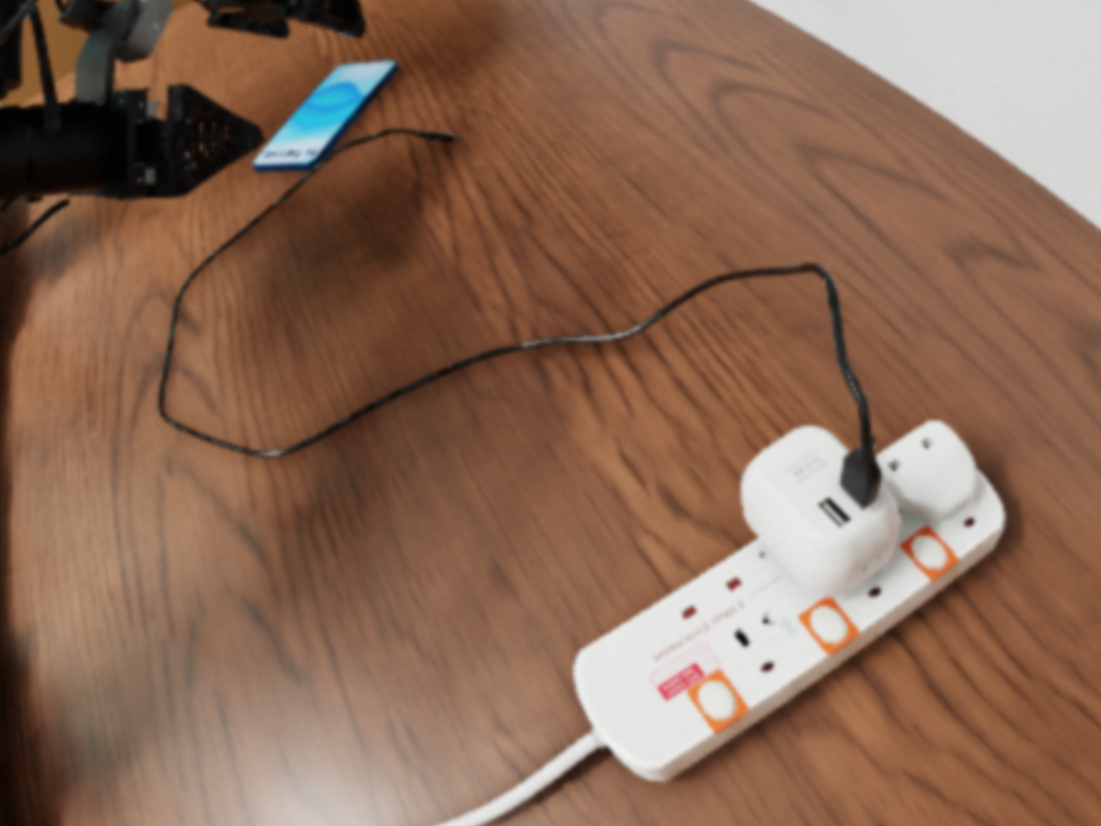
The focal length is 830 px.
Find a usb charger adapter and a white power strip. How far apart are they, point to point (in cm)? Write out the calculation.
Usb charger adapter: at (786, 486), depth ≈ 32.2 cm
White power strip: at (696, 699), depth ≈ 31.9 cm
Gap across the image ≈ 9.1 cm
Depth gap = 32.2 − 31.9 = 0.3 cm
Distance = √(gap across the image² + depth gap²) = √(9.1² + 0.3²) = 9.1 cm
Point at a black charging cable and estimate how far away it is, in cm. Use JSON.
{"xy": [827, 276], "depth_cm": 29.7}
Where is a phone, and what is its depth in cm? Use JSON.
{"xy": [316, 111], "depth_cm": 65.3}
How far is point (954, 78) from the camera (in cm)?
52.2
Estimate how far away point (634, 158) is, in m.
0.558
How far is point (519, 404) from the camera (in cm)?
44.5
